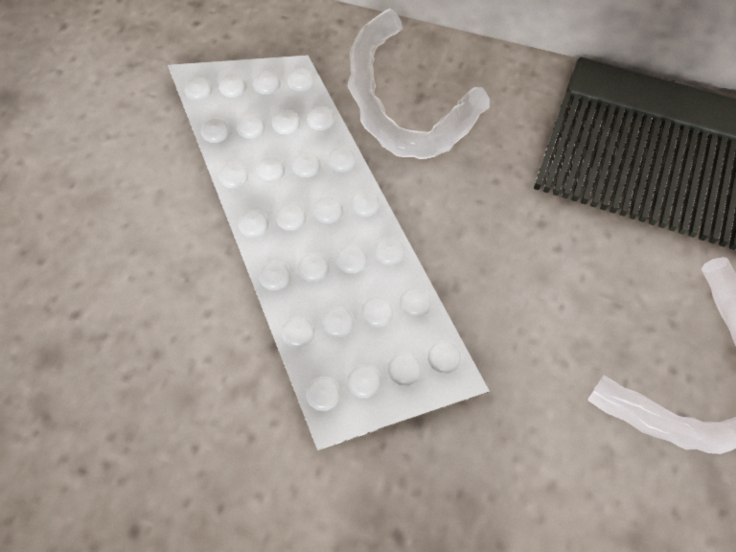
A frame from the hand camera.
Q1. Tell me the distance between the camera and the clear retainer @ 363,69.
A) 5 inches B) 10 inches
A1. B)

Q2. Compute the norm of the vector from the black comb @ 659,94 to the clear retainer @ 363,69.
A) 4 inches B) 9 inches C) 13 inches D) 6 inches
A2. A)

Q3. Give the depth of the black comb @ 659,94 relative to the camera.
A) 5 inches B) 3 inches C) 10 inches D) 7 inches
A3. C)

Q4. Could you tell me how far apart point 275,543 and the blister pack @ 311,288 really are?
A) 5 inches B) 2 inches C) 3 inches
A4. C)

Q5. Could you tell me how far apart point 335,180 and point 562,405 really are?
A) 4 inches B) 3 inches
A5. A)

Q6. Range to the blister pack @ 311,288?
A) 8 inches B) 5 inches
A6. A)

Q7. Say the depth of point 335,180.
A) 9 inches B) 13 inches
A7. A)

